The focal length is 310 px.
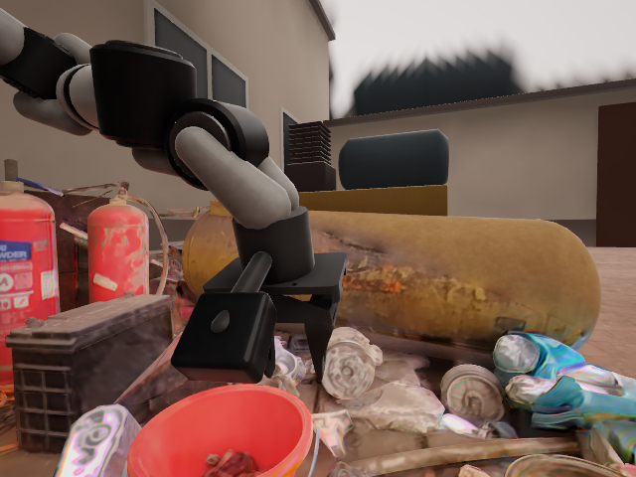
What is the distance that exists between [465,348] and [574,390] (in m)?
0.22

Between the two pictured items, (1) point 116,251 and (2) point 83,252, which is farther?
(2) point 83,252

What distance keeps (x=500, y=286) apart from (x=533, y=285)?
0.167ft

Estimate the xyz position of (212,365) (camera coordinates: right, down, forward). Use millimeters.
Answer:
(-48, 58, 140)

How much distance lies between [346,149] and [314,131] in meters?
0.12

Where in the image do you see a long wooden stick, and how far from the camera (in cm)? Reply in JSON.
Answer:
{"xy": [483, 448], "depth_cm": 44.2}

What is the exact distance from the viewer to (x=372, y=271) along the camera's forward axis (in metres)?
0.64

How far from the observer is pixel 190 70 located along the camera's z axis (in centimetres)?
20.9

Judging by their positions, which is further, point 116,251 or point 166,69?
point 116,251

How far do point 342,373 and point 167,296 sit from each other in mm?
406

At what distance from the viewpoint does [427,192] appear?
2.346 feet

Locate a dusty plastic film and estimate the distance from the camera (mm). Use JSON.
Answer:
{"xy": [423, 405], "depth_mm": 574}

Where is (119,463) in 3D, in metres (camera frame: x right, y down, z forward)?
(-0.234, 0.266, 0.362)

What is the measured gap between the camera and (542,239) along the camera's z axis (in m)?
0.57

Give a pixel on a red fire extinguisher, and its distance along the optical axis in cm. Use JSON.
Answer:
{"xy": [128, 236], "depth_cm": 72.1}

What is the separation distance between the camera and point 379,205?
2.472 feet

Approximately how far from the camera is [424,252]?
2.018ft

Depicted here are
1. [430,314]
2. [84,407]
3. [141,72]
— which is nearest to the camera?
[141,72]

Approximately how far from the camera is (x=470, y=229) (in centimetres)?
62.7

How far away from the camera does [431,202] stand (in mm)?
713
